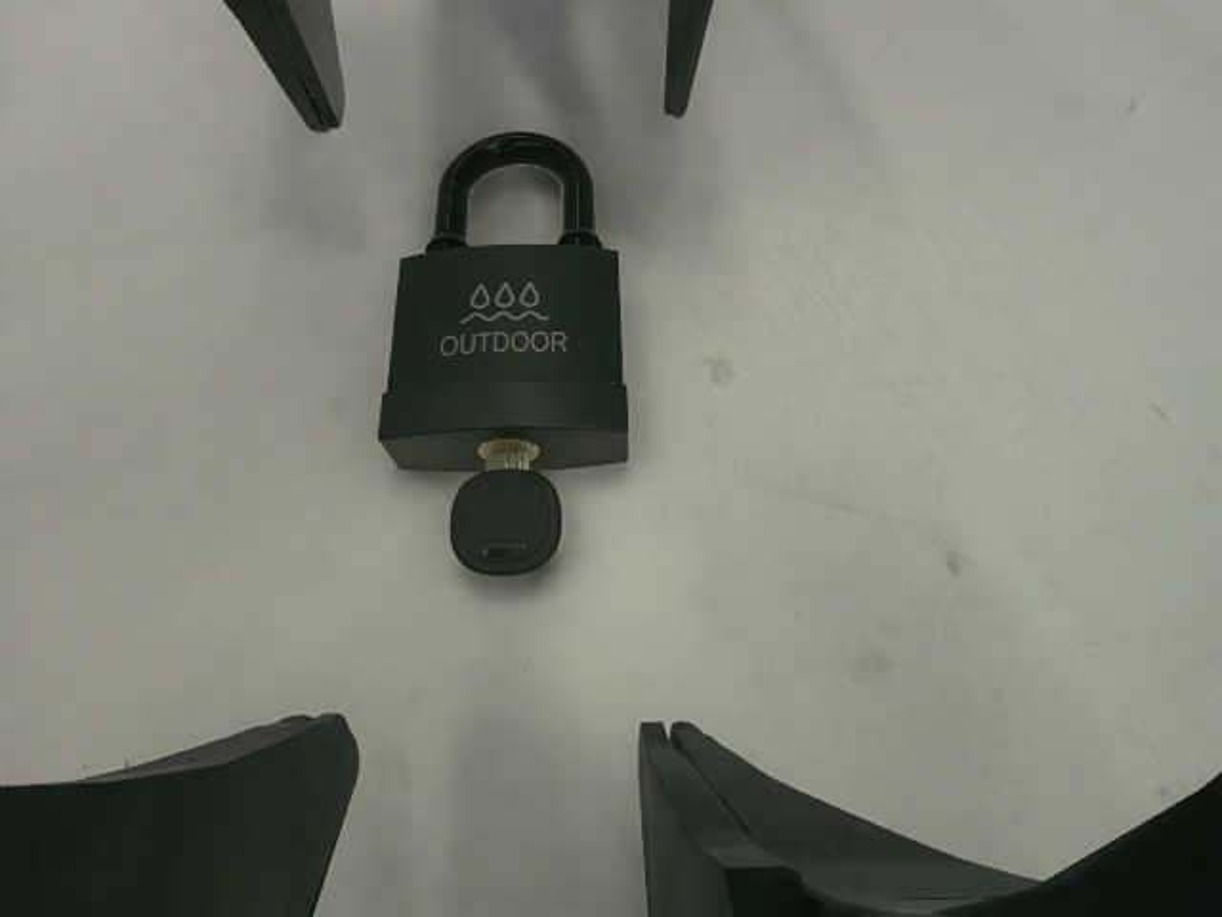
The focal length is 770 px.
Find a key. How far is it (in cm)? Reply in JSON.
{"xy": [516, 516], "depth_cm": 16.9}
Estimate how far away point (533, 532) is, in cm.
16.7
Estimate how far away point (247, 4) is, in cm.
15.0
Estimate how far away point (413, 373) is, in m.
0.18
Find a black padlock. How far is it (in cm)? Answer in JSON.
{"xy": [547, 371], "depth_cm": 17.3}
